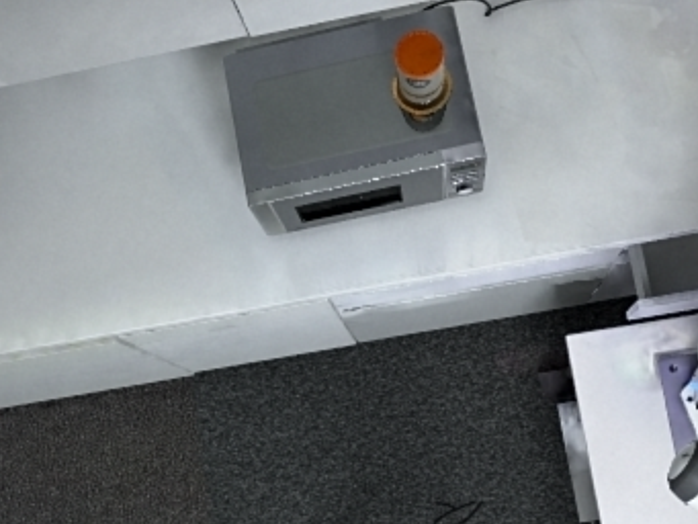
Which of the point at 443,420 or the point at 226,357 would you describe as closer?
the point at 226,357

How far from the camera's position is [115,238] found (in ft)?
7.735

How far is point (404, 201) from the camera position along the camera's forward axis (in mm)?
2248

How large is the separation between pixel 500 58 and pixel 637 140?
0.317 meters

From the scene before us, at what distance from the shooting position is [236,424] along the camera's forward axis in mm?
3163

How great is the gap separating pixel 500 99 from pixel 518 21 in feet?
0.546

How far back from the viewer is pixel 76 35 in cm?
162.8

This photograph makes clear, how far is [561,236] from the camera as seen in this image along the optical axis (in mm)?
2276

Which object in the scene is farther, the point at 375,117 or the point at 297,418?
the point at 297,418

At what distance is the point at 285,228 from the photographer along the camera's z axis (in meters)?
2.271

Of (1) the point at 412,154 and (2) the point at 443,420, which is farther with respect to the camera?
(2) the point at 443,420

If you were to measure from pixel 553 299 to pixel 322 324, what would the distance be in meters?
0.607

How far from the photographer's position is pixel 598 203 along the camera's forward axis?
228.3 centimetres

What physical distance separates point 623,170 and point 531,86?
0.814 ft

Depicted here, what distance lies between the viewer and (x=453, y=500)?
3.072 metres

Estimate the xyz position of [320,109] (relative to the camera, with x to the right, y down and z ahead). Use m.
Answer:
(-0.053, -0.276, 2.104)

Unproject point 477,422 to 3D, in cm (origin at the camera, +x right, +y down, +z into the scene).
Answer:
(34.6, 43.4, 310.6)
